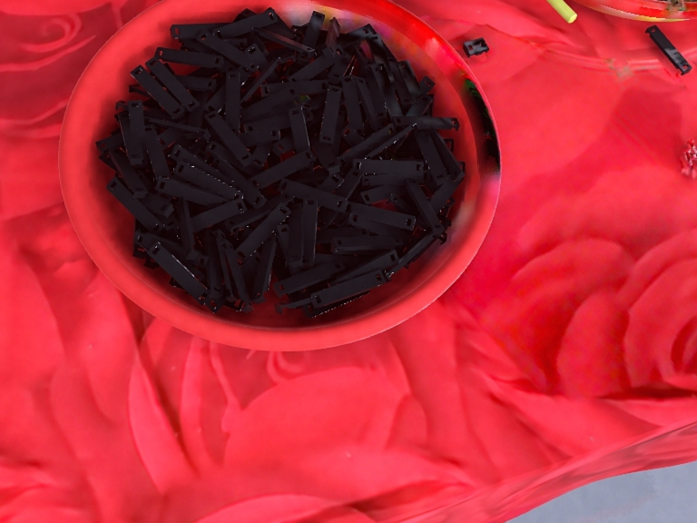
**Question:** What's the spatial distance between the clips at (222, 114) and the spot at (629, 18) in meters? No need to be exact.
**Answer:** 0.30 meters

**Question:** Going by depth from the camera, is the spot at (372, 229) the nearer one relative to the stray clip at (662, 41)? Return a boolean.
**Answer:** True

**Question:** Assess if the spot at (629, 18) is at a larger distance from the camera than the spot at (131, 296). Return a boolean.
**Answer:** True

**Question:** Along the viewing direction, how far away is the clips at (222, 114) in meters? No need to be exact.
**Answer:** 0.52 meters

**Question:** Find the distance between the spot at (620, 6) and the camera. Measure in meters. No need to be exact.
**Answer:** 0.57 meters

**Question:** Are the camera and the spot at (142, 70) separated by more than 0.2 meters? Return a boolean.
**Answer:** True

